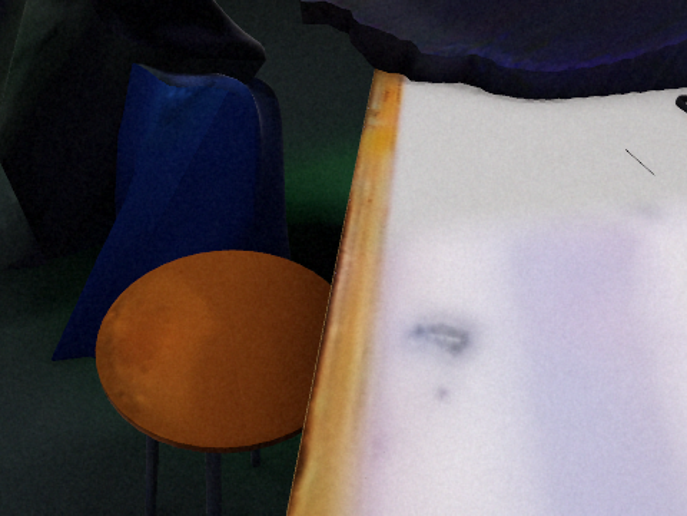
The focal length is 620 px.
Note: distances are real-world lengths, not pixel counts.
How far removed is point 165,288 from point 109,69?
37.9 centimetres

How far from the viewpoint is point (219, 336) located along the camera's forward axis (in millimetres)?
609

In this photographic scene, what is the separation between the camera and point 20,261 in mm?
1008

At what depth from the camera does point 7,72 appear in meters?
0.784

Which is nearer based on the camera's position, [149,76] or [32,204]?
[149,76]

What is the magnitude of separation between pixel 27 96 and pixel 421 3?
61.7 centimetres

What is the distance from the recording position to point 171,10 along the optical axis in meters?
0.866

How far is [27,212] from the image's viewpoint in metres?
1.006

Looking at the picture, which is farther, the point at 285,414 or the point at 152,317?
the point at 152,317

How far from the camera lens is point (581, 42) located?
0.572 meters

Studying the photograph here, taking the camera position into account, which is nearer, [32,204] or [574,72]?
[574,72]

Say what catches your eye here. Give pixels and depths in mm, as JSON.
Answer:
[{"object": "orange stool", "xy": [196, 360], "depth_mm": 583}]

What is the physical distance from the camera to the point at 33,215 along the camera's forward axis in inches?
39.72

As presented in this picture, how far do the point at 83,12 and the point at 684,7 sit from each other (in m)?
0.713

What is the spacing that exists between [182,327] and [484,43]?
394 mm

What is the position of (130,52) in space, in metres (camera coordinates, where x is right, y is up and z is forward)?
(-0.292, 0.282, 0.830)

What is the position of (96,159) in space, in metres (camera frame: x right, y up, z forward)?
(-0.381, 0.151, 0.926)

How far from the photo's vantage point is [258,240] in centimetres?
101.6
